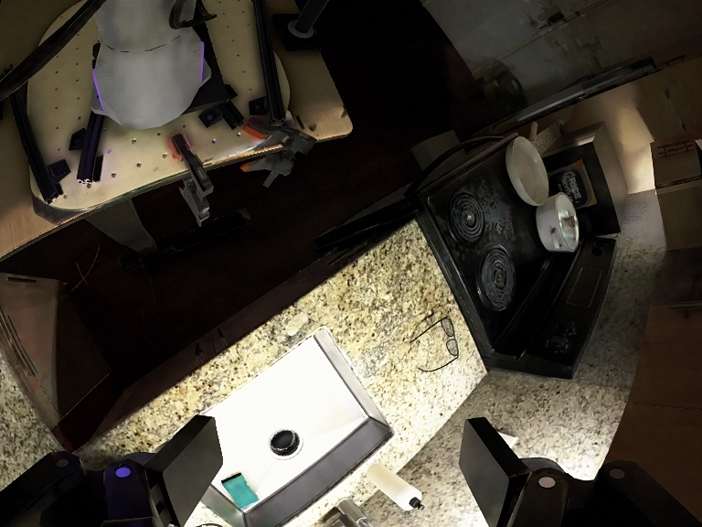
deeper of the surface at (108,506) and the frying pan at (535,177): frying pan at (535,177)
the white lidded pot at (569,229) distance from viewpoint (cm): 103.3
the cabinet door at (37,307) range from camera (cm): 63.9
